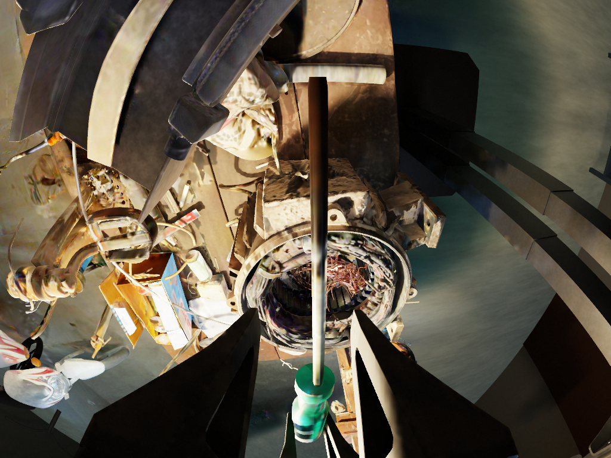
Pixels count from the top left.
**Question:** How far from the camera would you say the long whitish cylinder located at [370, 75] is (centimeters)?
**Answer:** 35.6 cm.

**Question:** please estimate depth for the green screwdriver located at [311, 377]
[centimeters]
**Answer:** The camera is 16.1 cm from the green screwdriver located at [311, 377].

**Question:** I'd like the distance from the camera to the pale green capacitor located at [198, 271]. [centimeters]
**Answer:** The pale green capacitor located at [198, 271] sits about 51.3 cm away.

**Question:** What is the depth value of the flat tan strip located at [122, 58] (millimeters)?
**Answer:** Depth: 109 mm.

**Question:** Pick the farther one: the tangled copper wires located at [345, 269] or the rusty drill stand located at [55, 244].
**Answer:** That's the tangled copper wires.

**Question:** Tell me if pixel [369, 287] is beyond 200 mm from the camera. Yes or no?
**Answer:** Yes.

